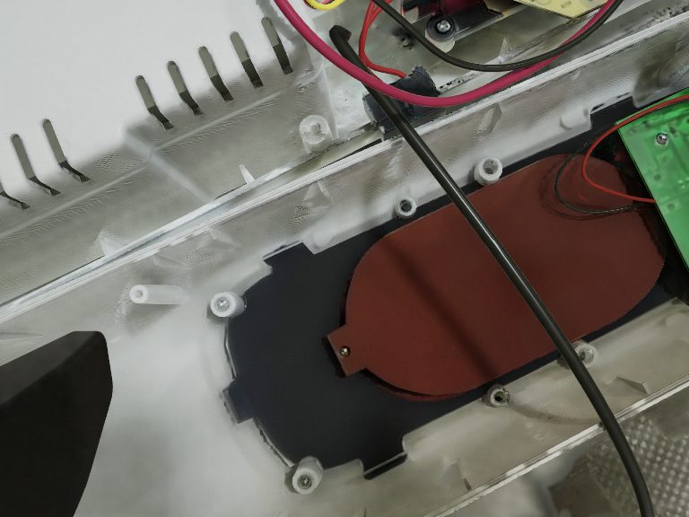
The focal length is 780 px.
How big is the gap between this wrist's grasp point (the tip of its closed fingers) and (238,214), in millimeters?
112

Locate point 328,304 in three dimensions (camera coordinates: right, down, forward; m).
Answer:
(-0.005, 0.016, 0.265)

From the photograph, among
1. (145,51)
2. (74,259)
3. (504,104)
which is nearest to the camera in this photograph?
(145,51)

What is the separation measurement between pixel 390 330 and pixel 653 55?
0.118m

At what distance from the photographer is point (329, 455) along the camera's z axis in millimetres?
258

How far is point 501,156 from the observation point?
257mm

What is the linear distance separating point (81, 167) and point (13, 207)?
0.020 metres

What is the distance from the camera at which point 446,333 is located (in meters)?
0.253

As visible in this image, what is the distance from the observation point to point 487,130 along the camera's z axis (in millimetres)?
241

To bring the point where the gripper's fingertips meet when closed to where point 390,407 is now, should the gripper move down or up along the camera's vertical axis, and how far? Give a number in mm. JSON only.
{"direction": "down", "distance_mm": 35}

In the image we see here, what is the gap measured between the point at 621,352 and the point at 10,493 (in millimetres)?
204

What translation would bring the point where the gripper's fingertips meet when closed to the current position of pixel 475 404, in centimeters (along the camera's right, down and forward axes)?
(3.3, 3.3, 14.5)

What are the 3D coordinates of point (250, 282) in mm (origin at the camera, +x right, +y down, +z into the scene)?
(-32, 8, 263)

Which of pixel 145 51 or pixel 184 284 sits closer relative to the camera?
pixel 145 51

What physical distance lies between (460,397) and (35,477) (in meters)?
0.184

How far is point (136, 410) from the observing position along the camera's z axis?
27.5 cm

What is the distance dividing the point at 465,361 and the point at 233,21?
132 millimetres

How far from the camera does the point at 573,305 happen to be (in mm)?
250

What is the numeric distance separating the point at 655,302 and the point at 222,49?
16.2 cm

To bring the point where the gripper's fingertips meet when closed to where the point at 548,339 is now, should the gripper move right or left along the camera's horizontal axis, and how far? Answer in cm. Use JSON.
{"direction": "right", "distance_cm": 5.6}

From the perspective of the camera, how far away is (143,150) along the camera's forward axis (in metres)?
0.186

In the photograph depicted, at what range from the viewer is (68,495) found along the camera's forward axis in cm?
9.6

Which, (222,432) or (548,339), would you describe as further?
(222,432)

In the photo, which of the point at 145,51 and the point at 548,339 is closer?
the point at 145,51

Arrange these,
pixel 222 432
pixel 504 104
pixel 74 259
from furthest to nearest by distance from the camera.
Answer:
pixel 222 432 → pixel 74 259 → pixel 504 104

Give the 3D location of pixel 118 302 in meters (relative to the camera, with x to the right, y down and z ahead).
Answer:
(-0.071, 0.014, 0.245)

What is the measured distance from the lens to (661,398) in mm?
205
